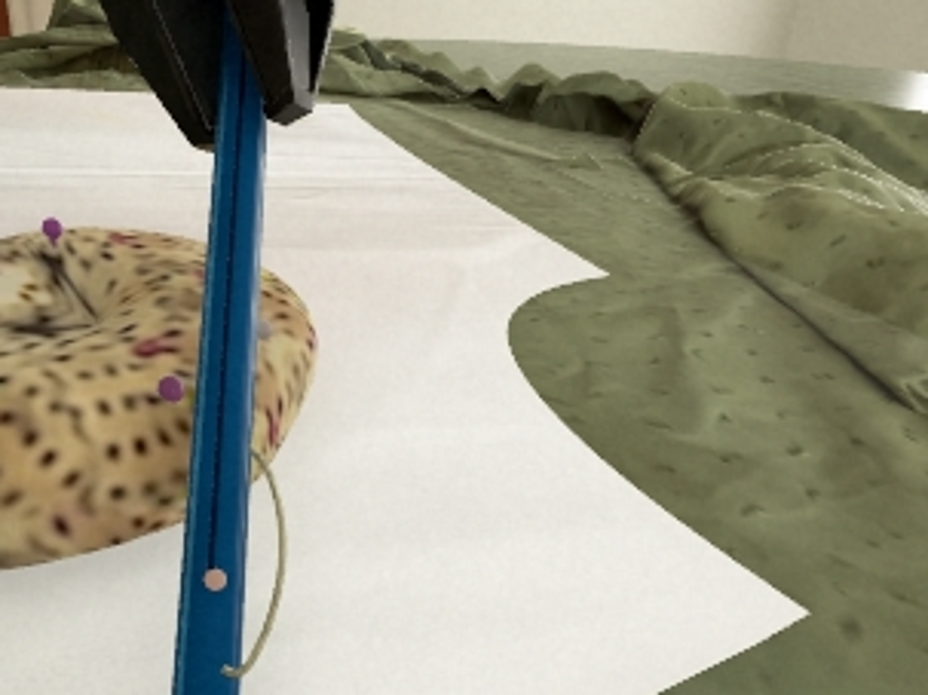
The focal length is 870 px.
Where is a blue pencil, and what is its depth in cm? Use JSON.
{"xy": [240, 185], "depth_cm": 11.2}
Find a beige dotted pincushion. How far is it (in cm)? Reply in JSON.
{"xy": [62, 368], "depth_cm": 13.1}
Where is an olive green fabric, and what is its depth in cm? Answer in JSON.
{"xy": [840, 393], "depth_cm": 20.9}
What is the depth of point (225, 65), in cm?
12.1
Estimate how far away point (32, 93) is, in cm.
46.9
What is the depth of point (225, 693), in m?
0.087
